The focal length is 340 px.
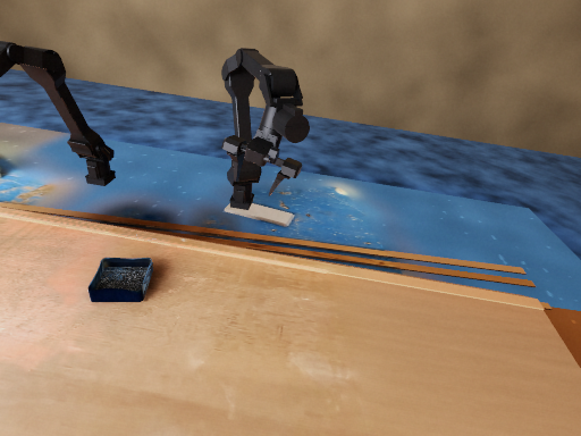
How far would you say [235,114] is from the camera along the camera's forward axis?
946mm

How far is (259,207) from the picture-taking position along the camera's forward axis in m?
1.637

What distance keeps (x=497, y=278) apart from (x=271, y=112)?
1.197 meters

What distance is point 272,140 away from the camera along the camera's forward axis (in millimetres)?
756

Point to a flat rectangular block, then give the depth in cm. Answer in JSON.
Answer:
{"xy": [284, 219], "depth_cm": 156.7}

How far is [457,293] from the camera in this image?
33.29 inches

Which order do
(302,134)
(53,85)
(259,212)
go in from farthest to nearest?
(259,212), (53,85), (302,134)

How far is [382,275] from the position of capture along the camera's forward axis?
2.853 feet

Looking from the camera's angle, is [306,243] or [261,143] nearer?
[261,143]

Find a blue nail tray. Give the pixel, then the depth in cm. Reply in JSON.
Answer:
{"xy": [117, 294], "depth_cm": 70.0}

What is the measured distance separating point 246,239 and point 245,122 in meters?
0.594

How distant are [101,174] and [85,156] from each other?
0.068 meters

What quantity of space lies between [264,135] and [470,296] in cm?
63.0

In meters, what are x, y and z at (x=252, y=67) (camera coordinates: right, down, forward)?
(-0.088, -0.347, 0.792)

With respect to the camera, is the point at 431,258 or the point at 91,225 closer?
the point at 91,225

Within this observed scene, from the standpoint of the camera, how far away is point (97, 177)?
1056 mm

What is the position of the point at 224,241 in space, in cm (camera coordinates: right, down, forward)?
(-26.8, 9.4, 138.5)

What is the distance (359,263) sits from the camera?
137.4cm

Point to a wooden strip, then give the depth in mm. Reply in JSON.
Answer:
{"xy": [444, 273], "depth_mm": 1383}

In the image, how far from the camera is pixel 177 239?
89.6 centimetres
